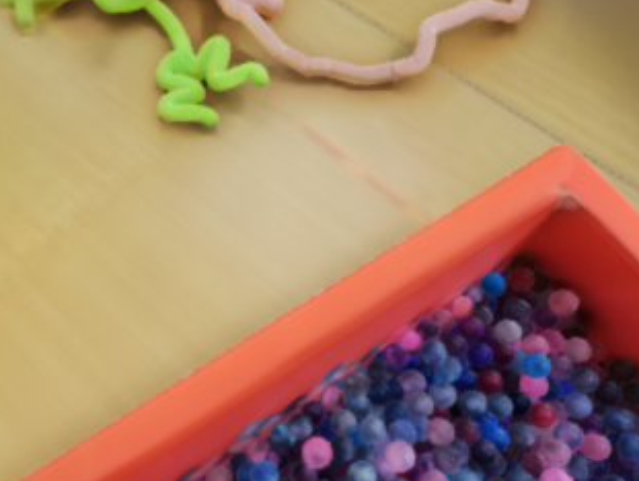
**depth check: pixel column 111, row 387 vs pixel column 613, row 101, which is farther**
pixel column 613, row 101

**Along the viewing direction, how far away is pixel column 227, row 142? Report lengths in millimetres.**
216 millimetres

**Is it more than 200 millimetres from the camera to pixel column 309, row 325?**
nope

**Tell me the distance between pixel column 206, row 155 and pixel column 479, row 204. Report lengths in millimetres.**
109 millimetres

